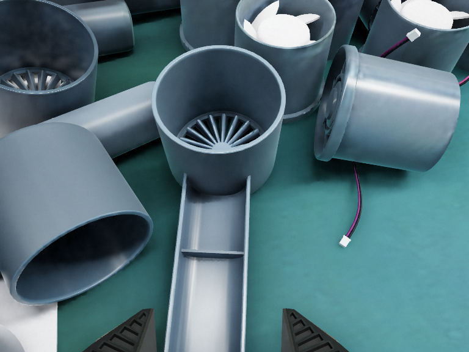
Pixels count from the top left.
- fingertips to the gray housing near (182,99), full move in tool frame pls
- left: 2.2 centimetres, then up: 8.5 centimetres, then forward: 8.1 centimetres
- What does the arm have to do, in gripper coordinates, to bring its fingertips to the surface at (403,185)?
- right: 10.0 centimetres, then up: 3.9 centimetres, then forward: 7.5 centimetres
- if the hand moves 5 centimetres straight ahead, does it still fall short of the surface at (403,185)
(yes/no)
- yes
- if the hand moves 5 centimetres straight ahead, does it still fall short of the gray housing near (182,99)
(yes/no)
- yes
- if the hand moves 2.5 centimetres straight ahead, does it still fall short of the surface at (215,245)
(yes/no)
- yes
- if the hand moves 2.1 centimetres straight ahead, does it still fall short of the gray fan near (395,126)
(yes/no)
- yes
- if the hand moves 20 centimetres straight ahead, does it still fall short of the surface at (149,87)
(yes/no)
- no
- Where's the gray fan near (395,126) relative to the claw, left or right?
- right
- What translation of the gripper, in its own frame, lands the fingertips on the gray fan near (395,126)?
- right: 8.1 centimetres, then up: 7.6 centimetres, then forward: 4.9 centimetres
